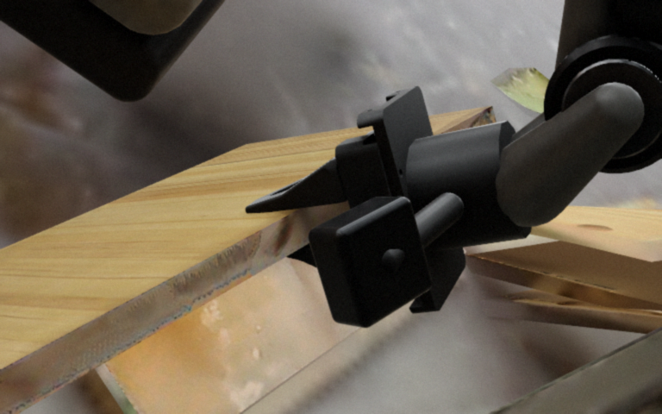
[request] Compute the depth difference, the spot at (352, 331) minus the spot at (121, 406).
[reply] ~137 mm
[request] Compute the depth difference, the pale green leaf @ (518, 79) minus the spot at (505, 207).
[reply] ~868 mm
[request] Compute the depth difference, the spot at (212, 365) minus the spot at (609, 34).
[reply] ~334 mm
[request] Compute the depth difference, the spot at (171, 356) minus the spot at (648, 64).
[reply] ~334 mm
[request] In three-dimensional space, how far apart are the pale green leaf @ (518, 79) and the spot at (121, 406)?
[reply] ~822 mm
